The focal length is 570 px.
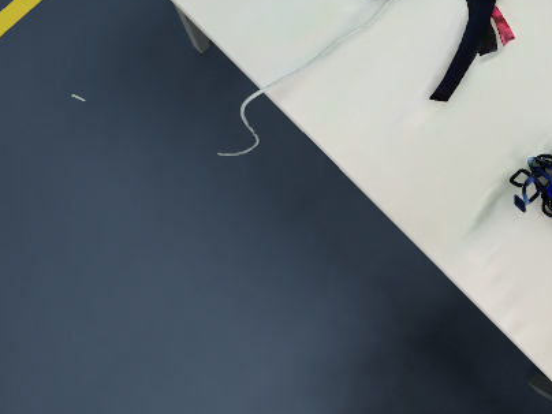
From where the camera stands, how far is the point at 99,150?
5.629ft

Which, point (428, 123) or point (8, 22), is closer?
point (428, 123)

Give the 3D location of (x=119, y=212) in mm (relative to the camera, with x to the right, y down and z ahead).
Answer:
(-461, 15, 1700)

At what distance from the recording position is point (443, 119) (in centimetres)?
92.1

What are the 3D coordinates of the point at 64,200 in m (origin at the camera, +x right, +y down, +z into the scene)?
(-0.625, -0.022, 1.707)

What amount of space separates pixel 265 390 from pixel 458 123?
3.376 ft

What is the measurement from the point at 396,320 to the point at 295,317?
288 mm

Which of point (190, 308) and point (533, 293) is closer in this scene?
point (533, 293)

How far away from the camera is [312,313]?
1.663m

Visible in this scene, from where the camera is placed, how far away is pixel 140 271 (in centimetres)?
168.5

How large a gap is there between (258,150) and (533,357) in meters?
1.009

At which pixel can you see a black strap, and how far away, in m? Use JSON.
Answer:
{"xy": [470, 49], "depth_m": 0.919}

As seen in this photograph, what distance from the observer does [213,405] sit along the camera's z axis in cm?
165.1

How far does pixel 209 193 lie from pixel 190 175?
79 millimetres

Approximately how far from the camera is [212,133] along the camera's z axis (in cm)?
171.1

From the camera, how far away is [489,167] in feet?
2.996

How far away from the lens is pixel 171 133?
171.4 cm

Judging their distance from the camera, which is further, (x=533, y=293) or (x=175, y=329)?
(x=175, y=329)
